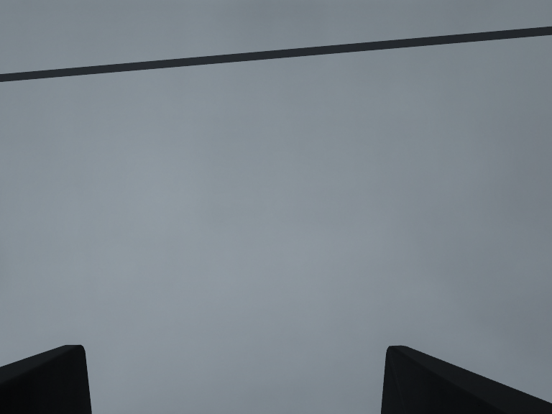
### I'd like the distance from the camera to pixel [402, 349]. I need it in cm.
6.7cm.

### Distance from camera to pixel [80, 356]: does it exceed 13cm?
No.

### I'm checking: pixel [425, 379] further than 13cm from the camera?
No.

### Give me the depth of pixel [72, 350]. I need it in cm.
6.5cm.

